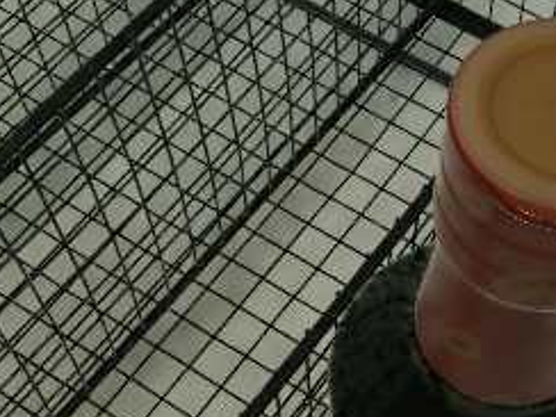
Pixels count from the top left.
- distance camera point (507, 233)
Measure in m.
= 0.132
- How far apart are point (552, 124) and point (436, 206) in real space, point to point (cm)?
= 2.3
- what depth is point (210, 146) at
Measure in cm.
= 43.5
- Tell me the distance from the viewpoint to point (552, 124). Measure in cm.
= 13.1
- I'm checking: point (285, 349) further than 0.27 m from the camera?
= yes
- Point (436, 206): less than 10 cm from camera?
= no
